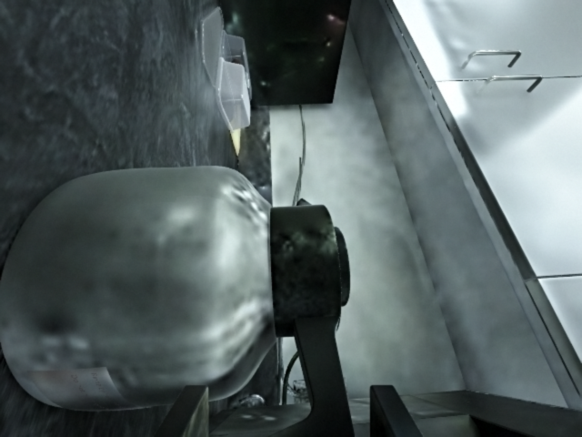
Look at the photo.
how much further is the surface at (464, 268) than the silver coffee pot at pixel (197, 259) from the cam approximately 40.0 centimeters
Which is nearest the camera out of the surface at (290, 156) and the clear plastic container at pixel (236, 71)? the clear plastic container at pixel (236, 71)
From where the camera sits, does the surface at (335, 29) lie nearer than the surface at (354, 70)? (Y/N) Y
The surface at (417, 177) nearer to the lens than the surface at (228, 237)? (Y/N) N
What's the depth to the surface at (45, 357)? approximately 11.0 centimeters
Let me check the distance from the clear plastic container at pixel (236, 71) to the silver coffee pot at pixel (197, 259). approximately 60.9 centimeters
